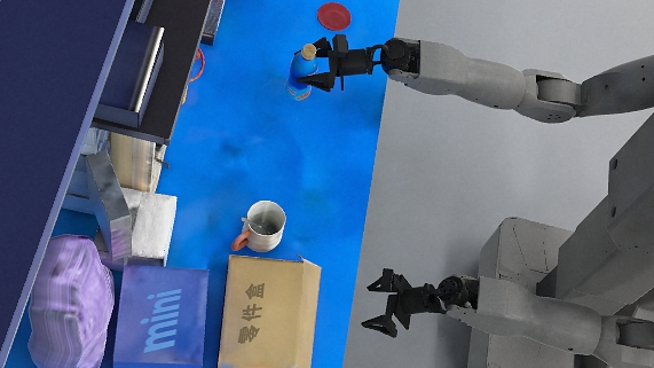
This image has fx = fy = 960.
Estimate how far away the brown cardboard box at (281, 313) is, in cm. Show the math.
True size ≈ 19.2 cm
Edges: (222, 307), (315, 317)
Size in pixels = √((315 − 222)² + (317 − 307)²) = 94 px
Distance = focal length × true size / size in pixels = 960 × 19.2 / 94 = 196.1 cm
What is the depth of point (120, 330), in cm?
180.3
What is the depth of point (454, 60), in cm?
212.9
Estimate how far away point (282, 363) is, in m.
1.870
